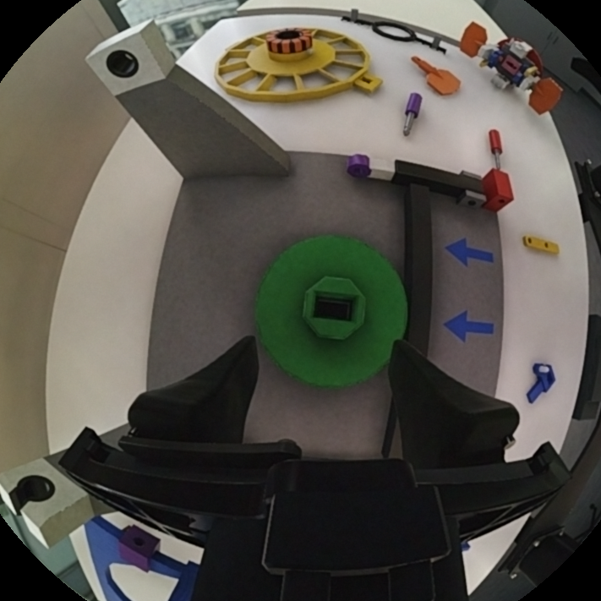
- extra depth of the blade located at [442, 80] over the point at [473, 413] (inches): 7
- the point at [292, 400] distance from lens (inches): 8
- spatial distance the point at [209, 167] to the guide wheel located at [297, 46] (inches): 9
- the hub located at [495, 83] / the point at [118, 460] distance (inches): 24
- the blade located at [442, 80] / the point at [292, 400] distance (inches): 18
